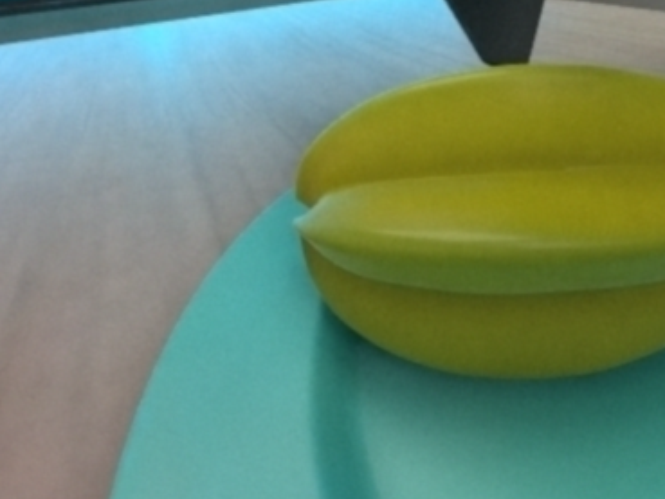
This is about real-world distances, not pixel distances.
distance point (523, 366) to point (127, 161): 19.3 cm
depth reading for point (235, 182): 18.6 cm
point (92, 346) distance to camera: 12.7 cm
